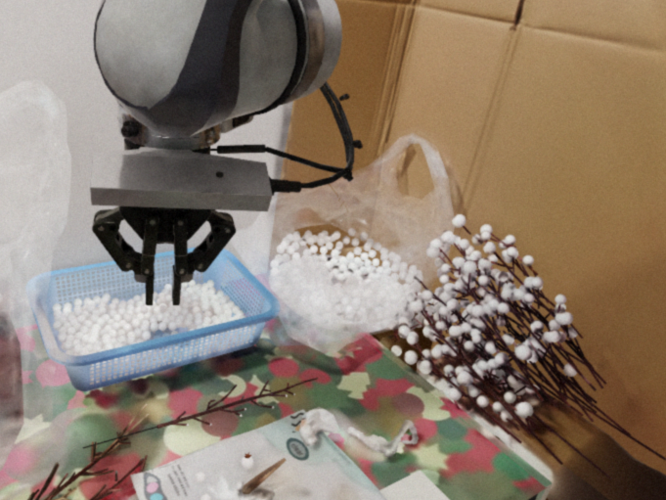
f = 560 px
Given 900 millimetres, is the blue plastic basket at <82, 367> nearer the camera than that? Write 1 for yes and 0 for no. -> 1
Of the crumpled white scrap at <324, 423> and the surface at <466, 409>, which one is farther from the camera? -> The surface at <466, 409>
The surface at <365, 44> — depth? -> 824 millimetres
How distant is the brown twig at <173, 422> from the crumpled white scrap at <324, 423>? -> 159 millimetres
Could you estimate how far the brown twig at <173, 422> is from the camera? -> 564 millimetres
